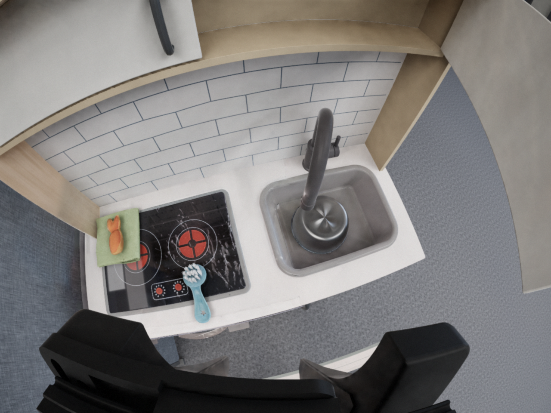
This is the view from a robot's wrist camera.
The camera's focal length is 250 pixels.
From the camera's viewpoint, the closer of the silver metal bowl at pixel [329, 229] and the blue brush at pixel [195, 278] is the blue brush.
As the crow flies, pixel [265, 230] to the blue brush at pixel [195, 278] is 0.147 m.
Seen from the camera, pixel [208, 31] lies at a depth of 0.216 m.
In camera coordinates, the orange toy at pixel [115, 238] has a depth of 0.385 m.
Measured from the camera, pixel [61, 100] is 0.161 m away.
